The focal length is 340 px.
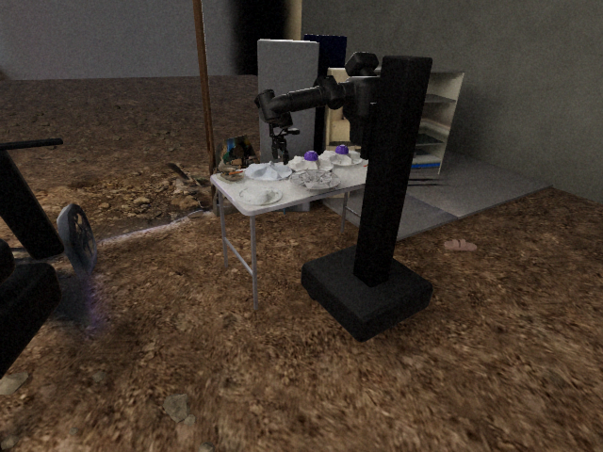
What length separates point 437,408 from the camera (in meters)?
1.60

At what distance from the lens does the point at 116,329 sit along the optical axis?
1.94 m

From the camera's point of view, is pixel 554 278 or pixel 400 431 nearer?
pixel 400 431

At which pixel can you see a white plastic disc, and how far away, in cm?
[252,192], 187.9 cm

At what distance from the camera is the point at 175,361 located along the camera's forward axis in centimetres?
177.1

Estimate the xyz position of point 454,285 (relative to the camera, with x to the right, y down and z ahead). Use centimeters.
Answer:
(107.5, 42.0, 240.0)

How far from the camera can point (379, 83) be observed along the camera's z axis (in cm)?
153.0

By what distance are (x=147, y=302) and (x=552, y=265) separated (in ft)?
9.78

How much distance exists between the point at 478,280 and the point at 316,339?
4.367 feet

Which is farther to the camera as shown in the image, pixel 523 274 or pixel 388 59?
pixel 523 274

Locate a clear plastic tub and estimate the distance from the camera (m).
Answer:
(219, 174), 2.078 m

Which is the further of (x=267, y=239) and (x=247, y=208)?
(x=267, y=239)

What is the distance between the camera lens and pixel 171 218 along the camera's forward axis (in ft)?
10.13

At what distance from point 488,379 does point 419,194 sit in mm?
2265

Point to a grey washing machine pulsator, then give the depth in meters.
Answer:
(326,177), 2.053 meters

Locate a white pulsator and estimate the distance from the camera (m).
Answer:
(335, 158), 2.447 m

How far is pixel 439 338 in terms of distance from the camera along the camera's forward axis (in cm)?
197.2

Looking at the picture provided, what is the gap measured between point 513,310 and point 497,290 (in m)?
0.19

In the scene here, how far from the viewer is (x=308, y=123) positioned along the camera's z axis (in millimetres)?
2892

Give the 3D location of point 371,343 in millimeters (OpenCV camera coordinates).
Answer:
(395, 660, 1923)

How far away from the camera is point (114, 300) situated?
2141mm
